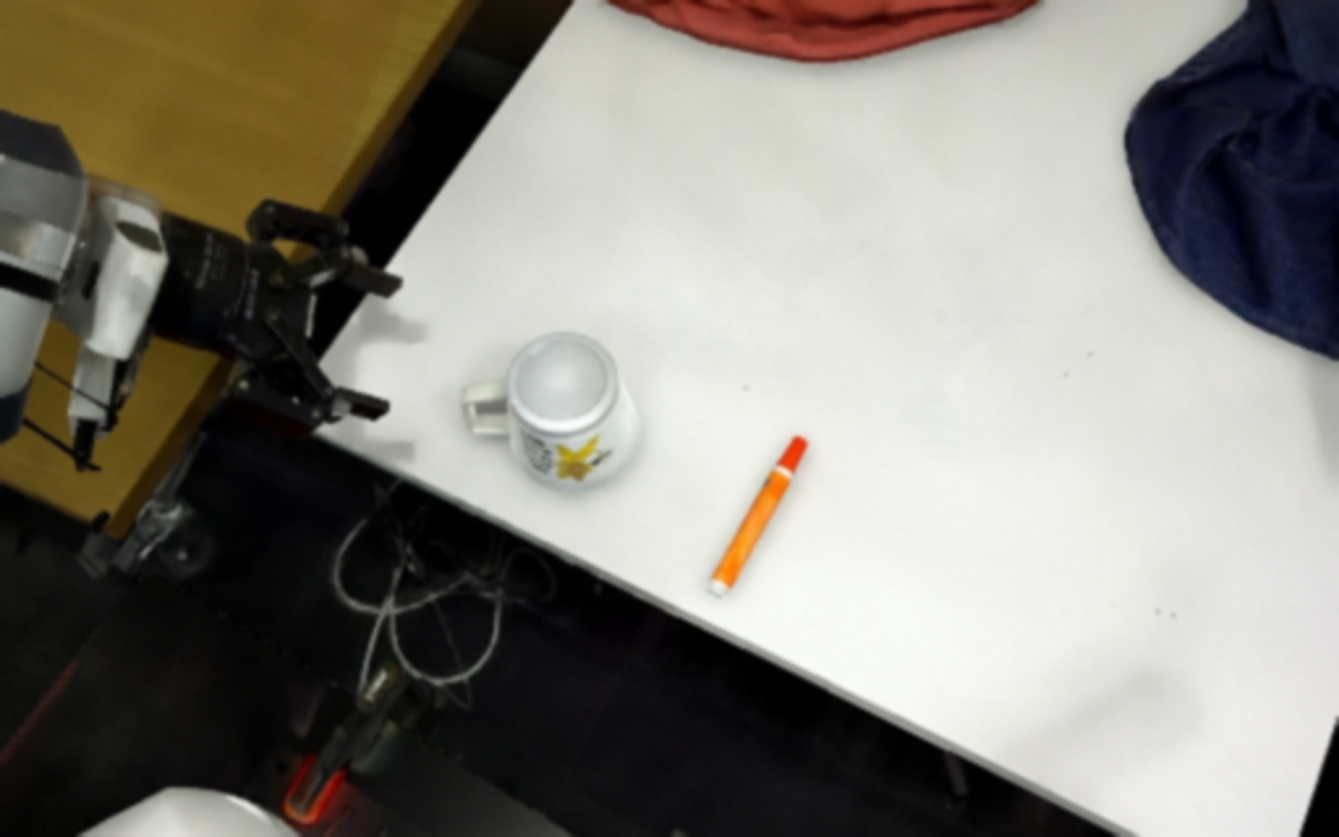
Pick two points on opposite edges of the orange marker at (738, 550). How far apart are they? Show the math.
True size ~ 10.6 cm
Edge pixels: (713, 596), (785, 468)
Apparent size = sqrt((785 - 713)**2 + (596 - 468)**2) = 147 px
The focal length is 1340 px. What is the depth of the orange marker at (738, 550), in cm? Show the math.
Depth = focal length * true size / apparent size = 1340 * 10.6 / 147 = 96.6 cm
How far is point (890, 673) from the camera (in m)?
0.902
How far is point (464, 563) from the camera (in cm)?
170.2
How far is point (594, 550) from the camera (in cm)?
94.9
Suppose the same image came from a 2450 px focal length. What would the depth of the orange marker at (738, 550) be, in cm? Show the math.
Depth = focal length * true size / apparent size = 2450 * 10.6 / 147 = 176.7 cm
